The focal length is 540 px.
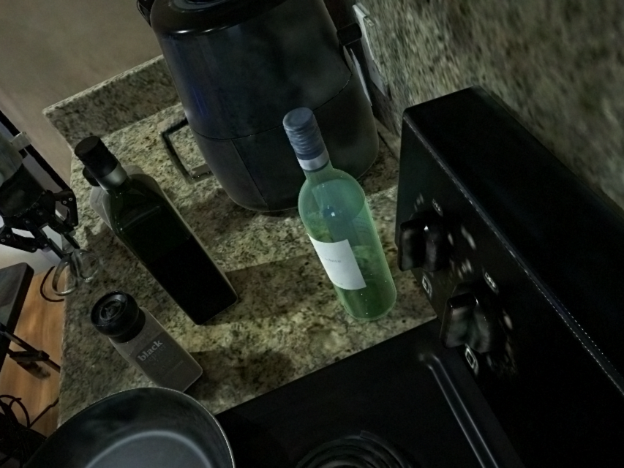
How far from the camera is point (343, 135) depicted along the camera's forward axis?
0.777 meters

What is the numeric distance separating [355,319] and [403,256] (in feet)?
1.037

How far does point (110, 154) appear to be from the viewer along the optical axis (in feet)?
1.935

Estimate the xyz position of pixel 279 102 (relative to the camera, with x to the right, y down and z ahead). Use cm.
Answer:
(-4.4, -17.6, 71.2)

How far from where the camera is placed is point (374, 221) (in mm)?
799

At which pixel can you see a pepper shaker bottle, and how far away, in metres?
(148,357), 0.637 metres

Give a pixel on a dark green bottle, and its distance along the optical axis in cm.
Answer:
[126,198], 61.3 cm

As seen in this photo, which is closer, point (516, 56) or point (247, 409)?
point (516, 56)

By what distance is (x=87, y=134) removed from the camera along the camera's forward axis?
119.2 cm

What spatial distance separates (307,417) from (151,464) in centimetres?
17.8

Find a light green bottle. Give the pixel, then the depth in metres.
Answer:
(346, 264), 0.597 metres

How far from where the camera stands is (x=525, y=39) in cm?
32.8

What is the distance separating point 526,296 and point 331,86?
505 mm

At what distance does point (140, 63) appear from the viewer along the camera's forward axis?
1141mm

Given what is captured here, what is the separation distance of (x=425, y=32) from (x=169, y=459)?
1.666 feet

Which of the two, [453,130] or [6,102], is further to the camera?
[6,102]

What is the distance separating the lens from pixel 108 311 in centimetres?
60.6

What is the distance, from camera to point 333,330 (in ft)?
2.293

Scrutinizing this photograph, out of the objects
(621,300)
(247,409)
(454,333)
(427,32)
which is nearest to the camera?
(621,300)

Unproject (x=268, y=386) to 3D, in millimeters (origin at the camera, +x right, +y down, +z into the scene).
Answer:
(-55, 192, 675)
